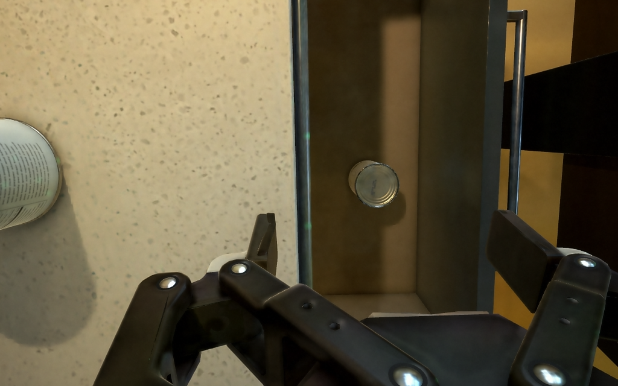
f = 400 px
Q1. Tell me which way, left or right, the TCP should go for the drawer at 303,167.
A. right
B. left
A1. B

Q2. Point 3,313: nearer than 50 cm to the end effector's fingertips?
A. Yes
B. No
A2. A

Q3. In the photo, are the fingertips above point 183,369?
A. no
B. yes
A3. B

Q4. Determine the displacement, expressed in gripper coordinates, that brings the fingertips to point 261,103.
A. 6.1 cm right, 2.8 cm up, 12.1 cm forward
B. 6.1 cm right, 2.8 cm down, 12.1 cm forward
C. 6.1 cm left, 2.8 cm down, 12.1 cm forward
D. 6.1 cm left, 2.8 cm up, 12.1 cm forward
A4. D

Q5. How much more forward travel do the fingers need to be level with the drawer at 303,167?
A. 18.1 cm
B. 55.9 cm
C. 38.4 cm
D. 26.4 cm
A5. A

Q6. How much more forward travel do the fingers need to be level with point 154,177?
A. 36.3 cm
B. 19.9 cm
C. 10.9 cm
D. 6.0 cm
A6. C

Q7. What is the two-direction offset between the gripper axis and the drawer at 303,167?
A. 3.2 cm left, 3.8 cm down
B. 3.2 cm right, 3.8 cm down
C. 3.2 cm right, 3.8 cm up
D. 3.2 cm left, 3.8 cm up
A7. A

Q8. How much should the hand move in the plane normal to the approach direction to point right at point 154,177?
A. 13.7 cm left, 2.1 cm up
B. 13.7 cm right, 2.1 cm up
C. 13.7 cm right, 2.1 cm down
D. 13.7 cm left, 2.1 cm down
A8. D

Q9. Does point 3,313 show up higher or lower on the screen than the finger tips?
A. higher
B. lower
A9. B

